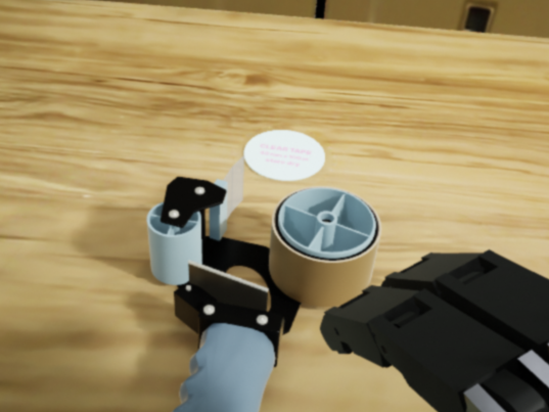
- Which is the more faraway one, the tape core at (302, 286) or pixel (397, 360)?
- The tape core at (302, 286).
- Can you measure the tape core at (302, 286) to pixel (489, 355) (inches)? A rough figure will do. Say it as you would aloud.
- Twelve inches.
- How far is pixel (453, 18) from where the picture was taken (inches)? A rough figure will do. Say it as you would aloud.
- Fifty-three inches.
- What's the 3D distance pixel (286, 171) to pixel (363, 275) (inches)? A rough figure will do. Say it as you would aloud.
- Six inches.
